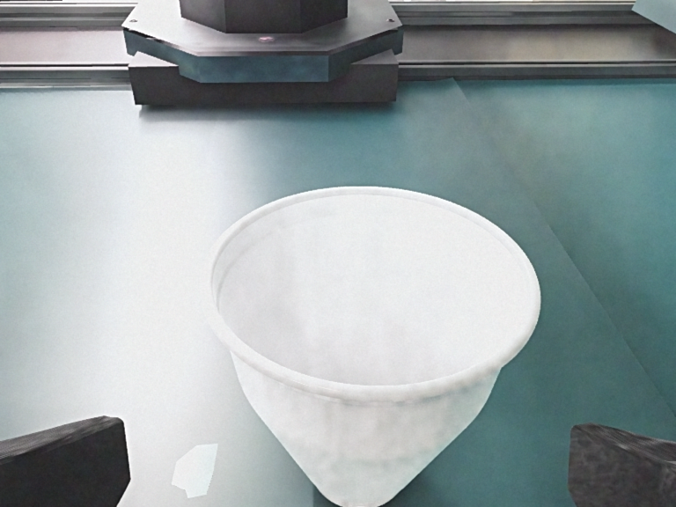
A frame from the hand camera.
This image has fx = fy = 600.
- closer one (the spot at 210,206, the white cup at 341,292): white cup at 341,292
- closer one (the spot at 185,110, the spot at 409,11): spot at 185,110
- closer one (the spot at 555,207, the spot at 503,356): spot at 503,356
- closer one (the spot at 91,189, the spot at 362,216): spot at 362,216
